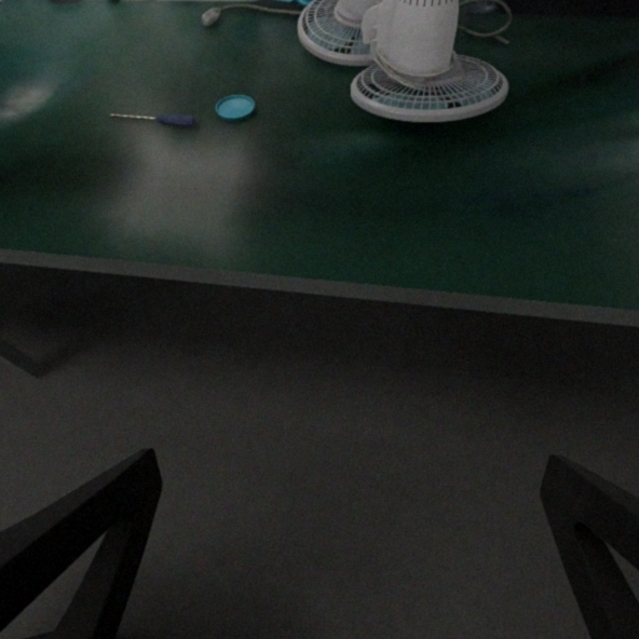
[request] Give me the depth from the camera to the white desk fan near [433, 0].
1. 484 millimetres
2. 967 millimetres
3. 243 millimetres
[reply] 1.
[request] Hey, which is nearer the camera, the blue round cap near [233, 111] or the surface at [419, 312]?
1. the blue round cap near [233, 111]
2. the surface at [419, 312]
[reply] 1.
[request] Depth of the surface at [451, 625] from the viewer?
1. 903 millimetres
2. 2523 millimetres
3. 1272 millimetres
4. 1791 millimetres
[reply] 1.
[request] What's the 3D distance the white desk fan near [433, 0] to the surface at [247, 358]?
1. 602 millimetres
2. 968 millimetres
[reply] 2.
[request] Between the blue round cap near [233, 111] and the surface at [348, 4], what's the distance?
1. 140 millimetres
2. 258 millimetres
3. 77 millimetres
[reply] 2.
